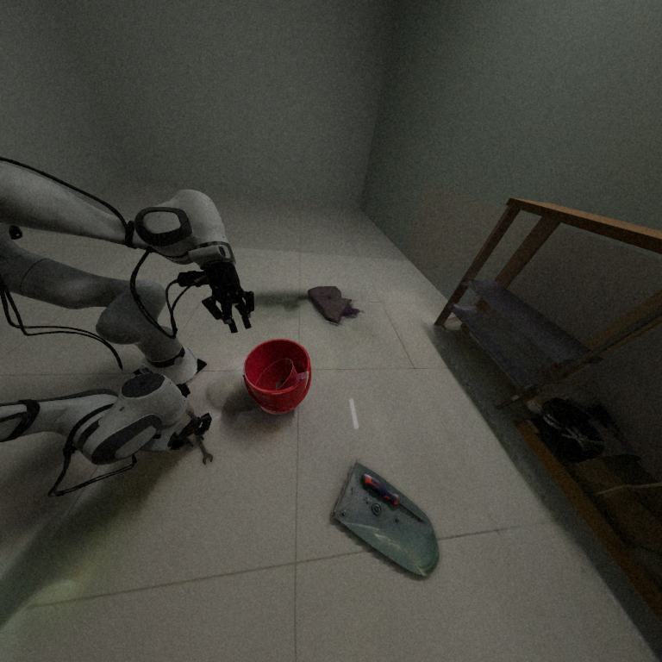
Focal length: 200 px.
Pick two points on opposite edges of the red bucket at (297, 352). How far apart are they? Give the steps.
Physical span ≈ 24.5 cm
Edges: (253, 399), (304, 348)
Apparent span = √((304 - 253)² + (399 - 348)²) = 72 px
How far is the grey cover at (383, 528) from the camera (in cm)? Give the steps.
Physical span ≈ 17.2 cm
Edges: (370, 545), (408, 498)
Apparent span = √((408 - 370)² + (545 - 498)²) = 60 px
Depth = focal length × physical span / apparent span = 200 × 17.2 / 60 = 57.3 cm
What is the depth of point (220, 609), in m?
0.451
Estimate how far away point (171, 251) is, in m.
0.481
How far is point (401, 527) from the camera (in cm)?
58.4
